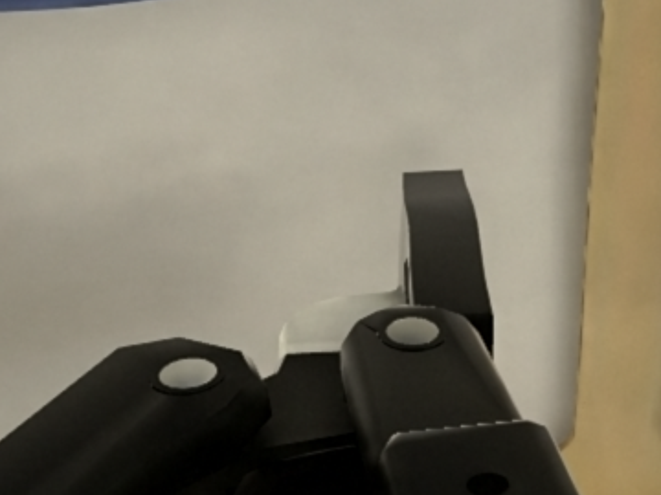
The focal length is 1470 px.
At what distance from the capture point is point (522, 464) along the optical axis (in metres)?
0.095

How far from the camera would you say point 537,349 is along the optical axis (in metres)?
0.229

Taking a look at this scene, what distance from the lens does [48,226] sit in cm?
21.2

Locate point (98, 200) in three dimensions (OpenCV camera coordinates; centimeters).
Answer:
(-3.2, -0.7, 20.9)

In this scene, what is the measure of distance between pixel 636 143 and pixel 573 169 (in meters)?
0.011

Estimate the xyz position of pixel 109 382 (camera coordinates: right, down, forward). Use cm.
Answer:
(-1.7, 1.1, 11.7)

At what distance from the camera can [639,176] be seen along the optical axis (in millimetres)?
204

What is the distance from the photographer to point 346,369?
120 millimetres

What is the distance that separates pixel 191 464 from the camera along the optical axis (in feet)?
0.364

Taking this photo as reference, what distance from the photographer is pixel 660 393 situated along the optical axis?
231mm

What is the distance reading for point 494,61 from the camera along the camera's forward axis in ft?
0.642

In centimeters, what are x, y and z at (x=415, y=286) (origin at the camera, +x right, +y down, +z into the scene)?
(0.8, 0.4, 13.6)

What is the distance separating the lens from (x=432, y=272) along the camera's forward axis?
0.453 feet
